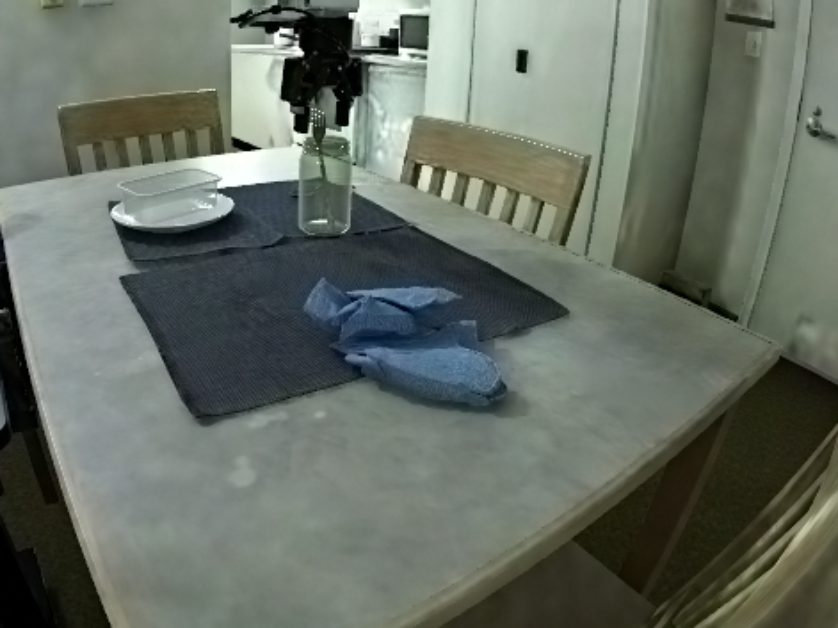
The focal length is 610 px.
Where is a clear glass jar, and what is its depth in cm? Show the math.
Position in the image: (328, 184)
Opposite edges: (325, 135), (325, 234)
Apparent size = 234 − 135 = 99 px
Physical size ≈ 15.2 cm
Depth = focal length × physical size ÷ apparent size = 610 × 15.2 ÷ 99 = 93.7 cm
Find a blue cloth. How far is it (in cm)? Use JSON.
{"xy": [447, 374], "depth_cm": 51.9}
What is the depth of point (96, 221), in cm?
94.2
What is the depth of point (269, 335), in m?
0.61
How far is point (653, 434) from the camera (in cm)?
47.3
